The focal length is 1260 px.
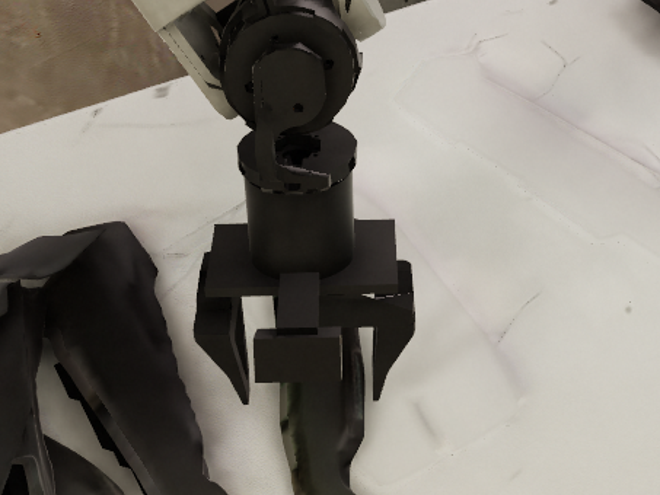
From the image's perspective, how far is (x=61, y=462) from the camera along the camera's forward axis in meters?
0.74

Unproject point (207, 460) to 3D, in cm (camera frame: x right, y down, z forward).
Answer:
(-7.3, 12.7, 74.5)

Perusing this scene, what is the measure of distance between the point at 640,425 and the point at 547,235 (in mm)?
134

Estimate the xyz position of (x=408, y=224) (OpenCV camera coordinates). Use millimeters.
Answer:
(49, -14, 813)

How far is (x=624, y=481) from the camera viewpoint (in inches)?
28.83

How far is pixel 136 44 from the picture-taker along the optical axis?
5.902ft

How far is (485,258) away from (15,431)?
1.010ft

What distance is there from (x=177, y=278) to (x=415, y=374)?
0.16 m

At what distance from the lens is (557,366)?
766 millimetres

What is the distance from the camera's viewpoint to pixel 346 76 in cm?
60.4

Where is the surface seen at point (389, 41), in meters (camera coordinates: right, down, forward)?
(0.040, -0.139, 0.877)

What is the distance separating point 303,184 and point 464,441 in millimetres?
209

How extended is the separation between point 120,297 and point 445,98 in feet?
0.84

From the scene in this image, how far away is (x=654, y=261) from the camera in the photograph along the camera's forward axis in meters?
0.80

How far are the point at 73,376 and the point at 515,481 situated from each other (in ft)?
0.88

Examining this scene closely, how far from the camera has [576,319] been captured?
0.78 meters

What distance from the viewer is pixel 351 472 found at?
73.9 cm

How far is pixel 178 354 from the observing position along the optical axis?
777 mm
